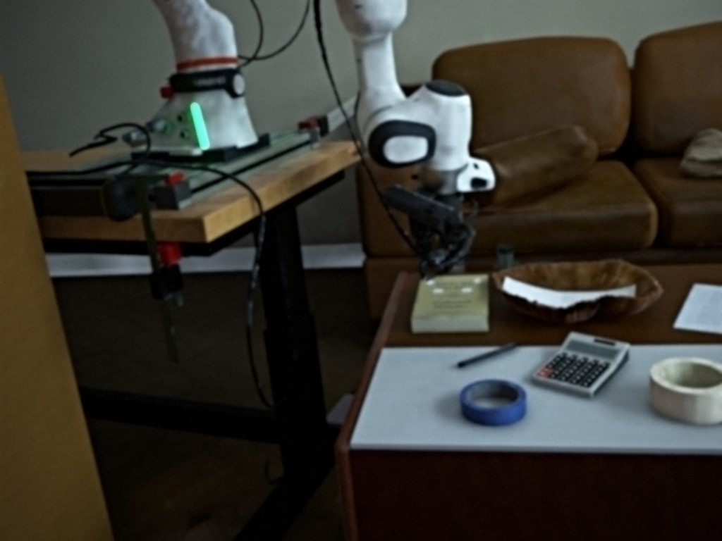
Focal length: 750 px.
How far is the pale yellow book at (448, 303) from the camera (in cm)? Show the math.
Physical span ~ 13.5 cm
Edges: (414, 304), (487, 303)
Apparent span = sqrt((487 - 414)**2 + (304 - 303)**2) = 73 px
Distance = focal length * physical span / apparent span = 750 * 13.5 / 73 = 138.7 cm
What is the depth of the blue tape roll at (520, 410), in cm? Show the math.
Physical span ~ 9.1 cm
Edges: (459, 402), (526, 402)
Apparent span = 526 - 459 = 67 px
Distance = focal length * physical span / apparent span = 750 * 9.1 / 67 = 101.9 cm
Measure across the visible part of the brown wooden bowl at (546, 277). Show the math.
Physical span ~ 28.1 cm
Edges: (502, 296), (660, 287)
Apparent span = sqrt((660 - 502)**2 + (296 - 287)**2) = 158 px
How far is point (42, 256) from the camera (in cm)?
120.9
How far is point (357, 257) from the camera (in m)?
3.17
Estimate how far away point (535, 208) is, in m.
2.04
